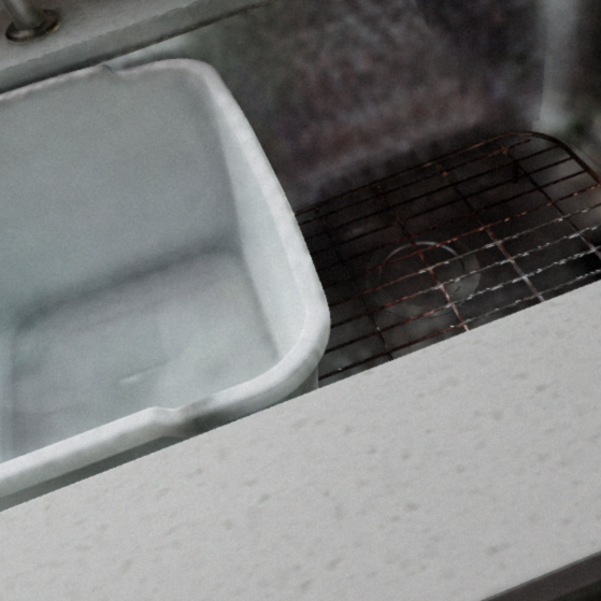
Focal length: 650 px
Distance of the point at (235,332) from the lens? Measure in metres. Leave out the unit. 0.592
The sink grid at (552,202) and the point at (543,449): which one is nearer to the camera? point at (543,449)
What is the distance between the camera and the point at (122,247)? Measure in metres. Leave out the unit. 0.642
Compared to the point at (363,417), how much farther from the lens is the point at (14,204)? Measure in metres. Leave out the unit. 0.328
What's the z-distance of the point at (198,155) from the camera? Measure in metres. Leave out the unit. 0.601
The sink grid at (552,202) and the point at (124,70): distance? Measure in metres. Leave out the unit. 0.410
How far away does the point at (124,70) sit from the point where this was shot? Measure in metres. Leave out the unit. 0.548
